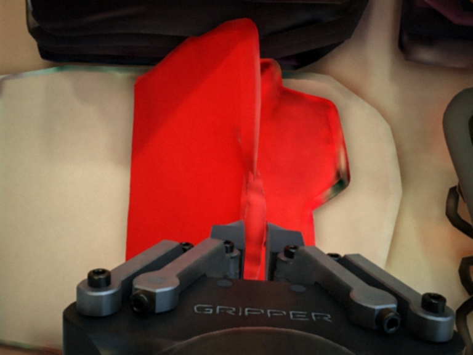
> The gripper needs to line up with the dark hanger at (452, 203); what side-to-side move does that take (cm)?
From here, 11.1 cm right.
> How much distance separates the camera from the dark hanger at (452, 203) (cm)?
I'd estimate 28.9 cm.
